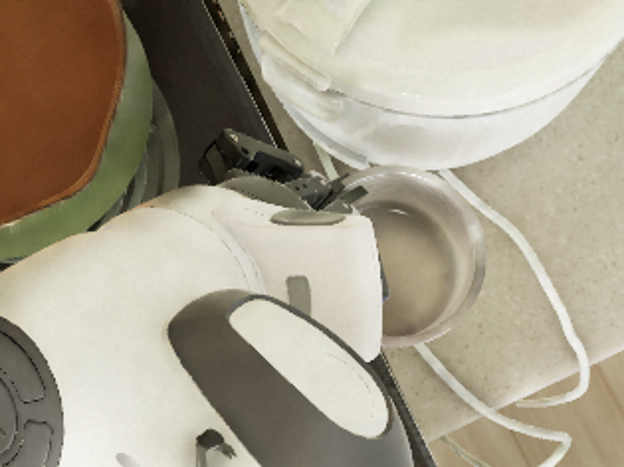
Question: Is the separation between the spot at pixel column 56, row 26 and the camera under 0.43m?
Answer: no

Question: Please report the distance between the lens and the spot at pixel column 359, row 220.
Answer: 0.525m

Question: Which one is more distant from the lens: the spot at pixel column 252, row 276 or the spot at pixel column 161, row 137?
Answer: the spot at pixel column 161, row 137

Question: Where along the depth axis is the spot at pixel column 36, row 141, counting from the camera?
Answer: 0.857m

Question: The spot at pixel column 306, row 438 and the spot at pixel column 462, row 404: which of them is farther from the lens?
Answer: the spot at pixel column 462, row 404

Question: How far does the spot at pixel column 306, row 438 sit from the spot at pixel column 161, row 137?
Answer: 0.484m

